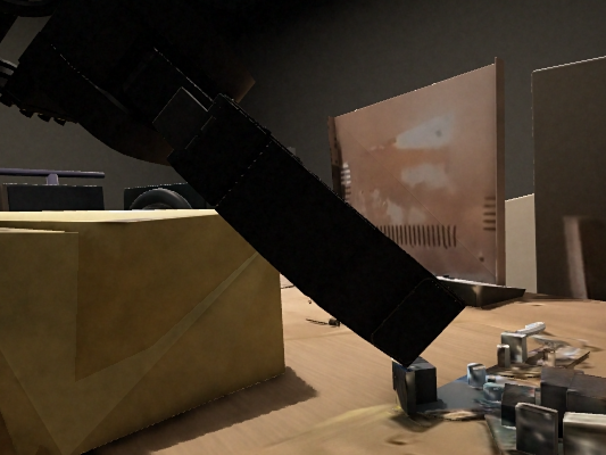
The circuit board at (508, 348) lies at roughly 402 mm from the camera.
The point at (512, 440) is at a depth of 281 mm.
The depth of the point at (233, 85) is 194 mm.
The range from the camera to the point at (97, 304) is 320 mm.
The distance from the camera to the point at (582, 444) is 236 mm.
